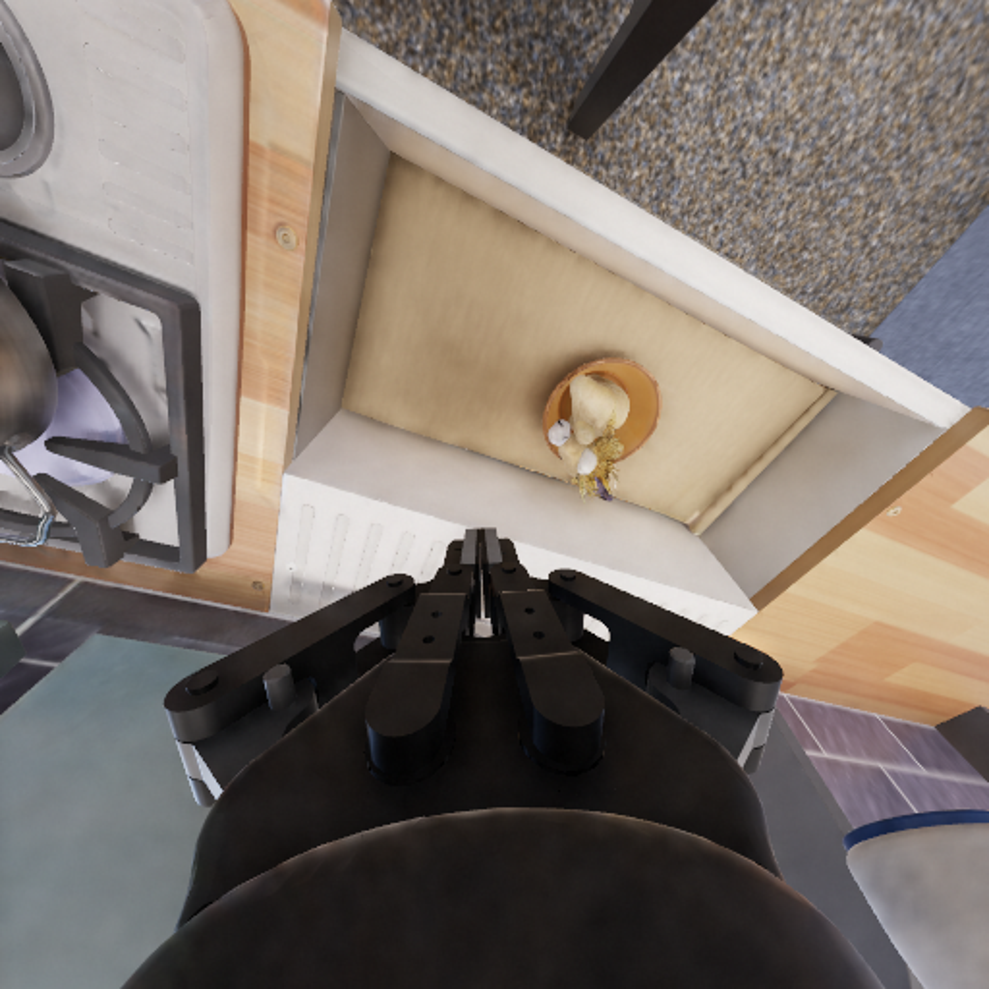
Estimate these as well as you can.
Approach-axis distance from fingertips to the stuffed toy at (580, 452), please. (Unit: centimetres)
8.7 cm
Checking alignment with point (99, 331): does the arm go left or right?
left
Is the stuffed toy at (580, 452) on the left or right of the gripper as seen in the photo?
right
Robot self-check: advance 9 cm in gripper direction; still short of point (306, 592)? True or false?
false
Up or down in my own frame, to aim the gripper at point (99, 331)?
up
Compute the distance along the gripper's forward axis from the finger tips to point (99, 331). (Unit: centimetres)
0.6 cm
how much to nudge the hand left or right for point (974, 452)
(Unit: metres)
0.262 m to the right
